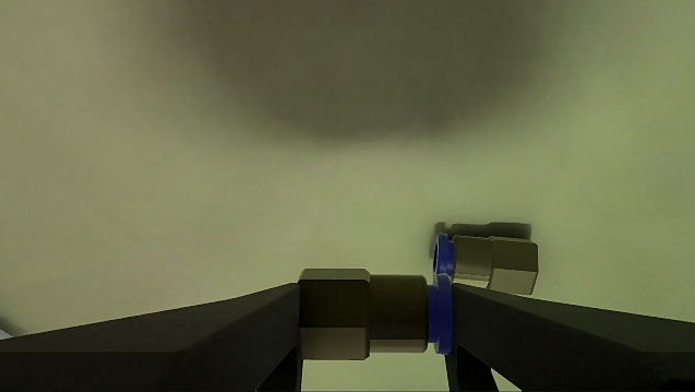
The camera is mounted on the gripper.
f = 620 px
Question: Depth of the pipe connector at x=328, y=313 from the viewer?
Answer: Its depth is about 11 centimetres.

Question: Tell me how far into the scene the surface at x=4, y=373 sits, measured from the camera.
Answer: Estimated at 4 centimetres.

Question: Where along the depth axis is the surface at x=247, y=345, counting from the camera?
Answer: 7 centimetres or so.

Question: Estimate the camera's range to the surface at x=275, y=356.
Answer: Its depth is about 9 centimetres.

